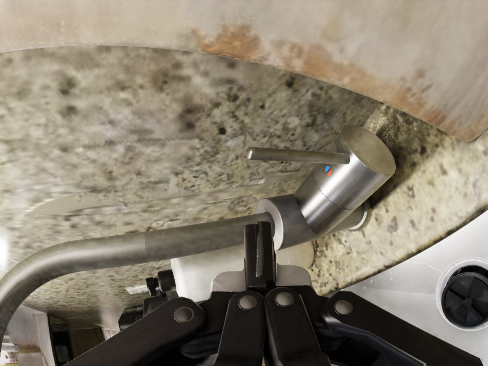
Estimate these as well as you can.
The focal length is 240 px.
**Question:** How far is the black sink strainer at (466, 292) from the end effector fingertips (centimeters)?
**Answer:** roughly 34.0 cm

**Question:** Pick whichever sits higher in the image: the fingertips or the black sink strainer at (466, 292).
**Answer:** the fingertips

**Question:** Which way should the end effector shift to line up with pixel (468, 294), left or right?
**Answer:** right

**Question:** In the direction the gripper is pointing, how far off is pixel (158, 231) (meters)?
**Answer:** roughly 0.037 m

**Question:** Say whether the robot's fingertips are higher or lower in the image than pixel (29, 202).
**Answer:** lower

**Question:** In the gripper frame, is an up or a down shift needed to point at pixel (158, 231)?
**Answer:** down

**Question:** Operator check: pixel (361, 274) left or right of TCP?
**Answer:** right

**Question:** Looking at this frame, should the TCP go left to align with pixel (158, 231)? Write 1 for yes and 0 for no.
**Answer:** 1

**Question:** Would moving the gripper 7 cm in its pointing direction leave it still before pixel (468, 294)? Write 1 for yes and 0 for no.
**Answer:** 0

